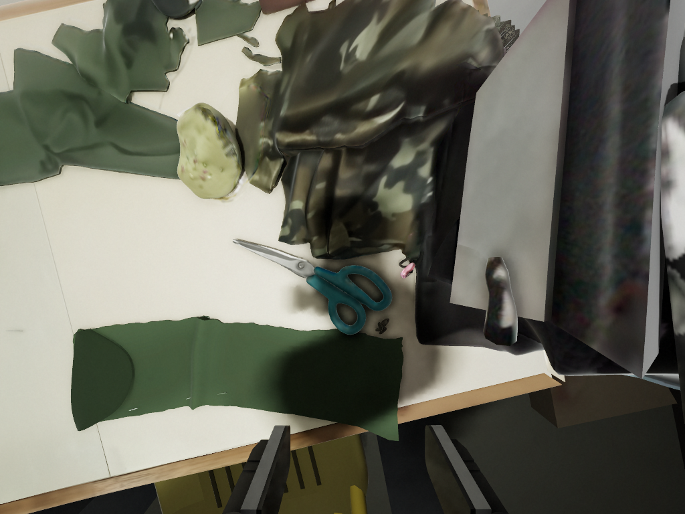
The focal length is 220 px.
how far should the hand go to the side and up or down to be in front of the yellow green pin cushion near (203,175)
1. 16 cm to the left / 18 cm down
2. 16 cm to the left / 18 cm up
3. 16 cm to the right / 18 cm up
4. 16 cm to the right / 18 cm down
2
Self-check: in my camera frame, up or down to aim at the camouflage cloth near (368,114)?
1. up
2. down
1
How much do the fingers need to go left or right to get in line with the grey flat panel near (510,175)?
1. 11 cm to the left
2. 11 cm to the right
2
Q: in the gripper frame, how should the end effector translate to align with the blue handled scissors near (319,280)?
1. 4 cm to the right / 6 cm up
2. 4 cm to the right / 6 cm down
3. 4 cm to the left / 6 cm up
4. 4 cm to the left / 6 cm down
3
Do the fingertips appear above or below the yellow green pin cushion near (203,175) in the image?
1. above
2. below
2
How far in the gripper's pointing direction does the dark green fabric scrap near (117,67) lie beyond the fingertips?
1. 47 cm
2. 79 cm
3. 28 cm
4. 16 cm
4
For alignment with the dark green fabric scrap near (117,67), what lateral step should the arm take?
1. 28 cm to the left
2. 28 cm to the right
1
